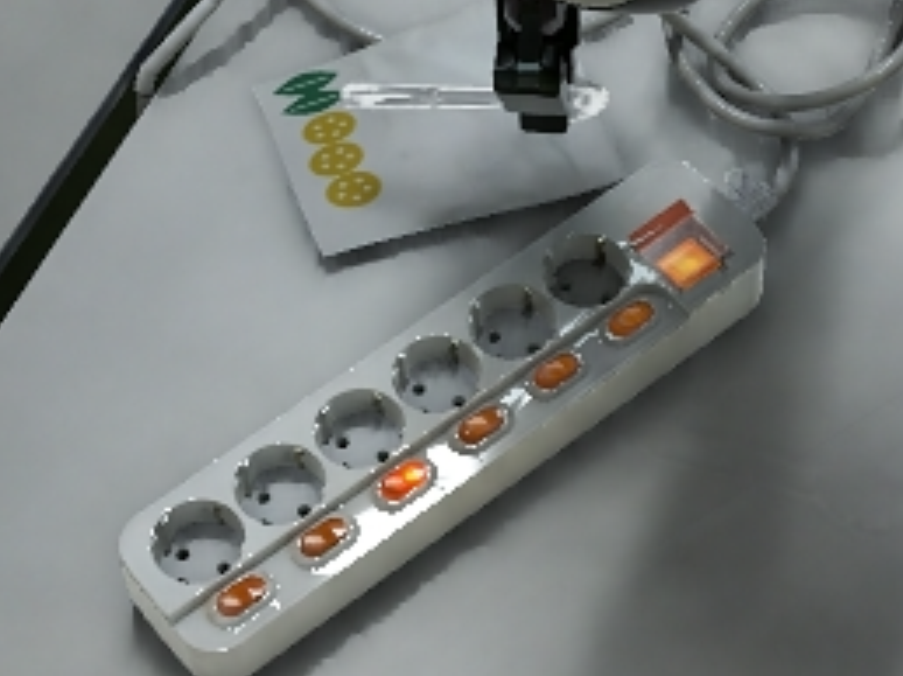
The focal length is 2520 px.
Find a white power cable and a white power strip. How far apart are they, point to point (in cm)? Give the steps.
White power cable: at (792, 131), depth ≈ 117.9 cm
White power strip: at (481, 401), depth ≈ 107.4 cm
Offset across the image ≈ 18.6 cm
Depth offset = 117.9 - 107.4 = 10.5 cm
Straight-line distance = √(offset across the image² + depth offset²) = √(18.6² + 10.5²) = 21.4 cm
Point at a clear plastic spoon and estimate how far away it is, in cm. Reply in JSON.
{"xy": [369, 99], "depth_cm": 114.1}
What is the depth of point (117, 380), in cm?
112.9
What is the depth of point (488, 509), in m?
1.086
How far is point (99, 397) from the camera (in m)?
1.124
